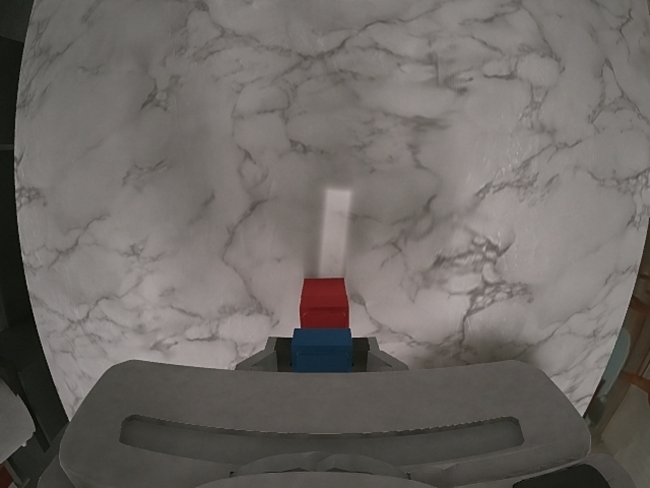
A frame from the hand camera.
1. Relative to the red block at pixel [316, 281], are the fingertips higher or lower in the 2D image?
Lower.
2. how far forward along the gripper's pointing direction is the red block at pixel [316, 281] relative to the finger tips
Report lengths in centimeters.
Roughly 7.6 centimeters.
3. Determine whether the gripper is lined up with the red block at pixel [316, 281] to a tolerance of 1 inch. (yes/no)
Yes
